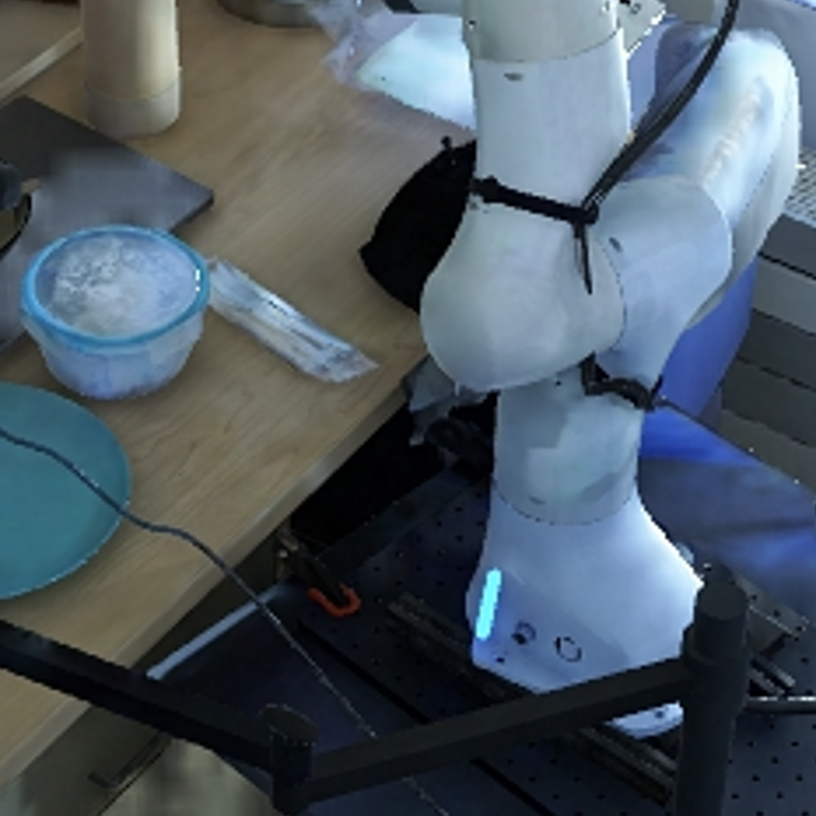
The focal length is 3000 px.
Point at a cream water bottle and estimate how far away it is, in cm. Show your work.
Pixel: (134, 40)
Edge pixels: (80, 38), (174, 33)
Apparent size = sqrt((174 - 80)**2 + (38 - 33)**2) = 94 px
True size ~ 9.0 cm
Depth = focal length * true size / apparent size = 3000 * 9.0 / 94 = 287.2 cm
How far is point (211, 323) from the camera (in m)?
2.710
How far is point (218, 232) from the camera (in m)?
2.817
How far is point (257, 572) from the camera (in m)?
2.583
